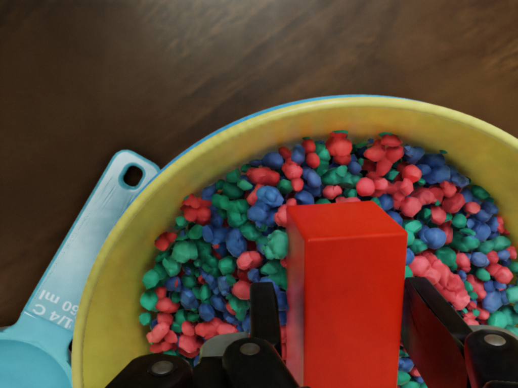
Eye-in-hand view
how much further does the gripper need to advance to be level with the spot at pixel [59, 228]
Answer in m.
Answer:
around 0.072 m
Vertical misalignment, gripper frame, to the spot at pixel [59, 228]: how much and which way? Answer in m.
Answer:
up 0.005 m
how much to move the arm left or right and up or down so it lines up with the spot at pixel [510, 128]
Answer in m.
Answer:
right 0.085 m, then up 0.047 m
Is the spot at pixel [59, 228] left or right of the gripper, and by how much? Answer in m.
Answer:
left 0.106 m
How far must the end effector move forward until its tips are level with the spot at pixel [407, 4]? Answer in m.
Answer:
around 0.073 m
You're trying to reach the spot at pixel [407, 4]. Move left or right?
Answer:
right
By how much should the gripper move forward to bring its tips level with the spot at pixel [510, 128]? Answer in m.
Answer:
around 0.073 m
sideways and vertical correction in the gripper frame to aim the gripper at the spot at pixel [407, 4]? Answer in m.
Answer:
right 0.038 m, then up 0.096 m
